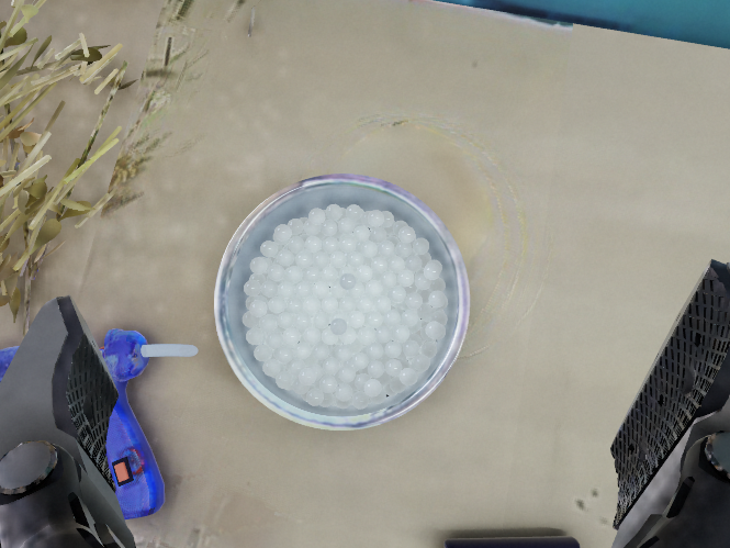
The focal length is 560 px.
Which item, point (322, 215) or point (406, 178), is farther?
point (406, 178)

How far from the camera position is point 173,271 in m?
0.341

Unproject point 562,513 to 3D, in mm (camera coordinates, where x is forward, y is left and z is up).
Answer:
(309, -110, -132)

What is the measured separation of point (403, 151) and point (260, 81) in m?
0.104

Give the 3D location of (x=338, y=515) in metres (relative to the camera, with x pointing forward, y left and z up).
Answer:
(0.314, 0.015, -0.134)

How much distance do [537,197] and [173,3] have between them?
0.890ft

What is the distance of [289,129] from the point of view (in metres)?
0.353

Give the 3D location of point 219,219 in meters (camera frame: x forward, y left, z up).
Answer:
(0.345, 0.090, 0.034)

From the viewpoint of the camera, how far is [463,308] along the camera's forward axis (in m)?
0.267

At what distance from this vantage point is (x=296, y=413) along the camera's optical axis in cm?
26.4

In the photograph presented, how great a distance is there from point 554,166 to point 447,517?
0.217m

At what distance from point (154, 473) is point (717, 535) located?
0.984ft

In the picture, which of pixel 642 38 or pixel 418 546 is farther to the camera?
pixel 642 38

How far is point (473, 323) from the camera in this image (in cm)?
32.8

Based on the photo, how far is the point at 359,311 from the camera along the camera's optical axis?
0.301 meters

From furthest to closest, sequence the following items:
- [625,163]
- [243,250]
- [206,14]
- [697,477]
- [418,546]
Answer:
[206,14], [625,163], [418,546], [243,250], [697,477]

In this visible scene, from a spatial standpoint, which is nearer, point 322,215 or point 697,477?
point 697,477

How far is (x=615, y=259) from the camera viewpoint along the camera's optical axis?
33.0cm

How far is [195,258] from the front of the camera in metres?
0.342

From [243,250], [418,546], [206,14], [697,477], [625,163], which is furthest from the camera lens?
[206,14]

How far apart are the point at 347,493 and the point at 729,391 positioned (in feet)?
0.881

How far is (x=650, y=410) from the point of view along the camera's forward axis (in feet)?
0.359

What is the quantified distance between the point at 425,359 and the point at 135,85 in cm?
25.7
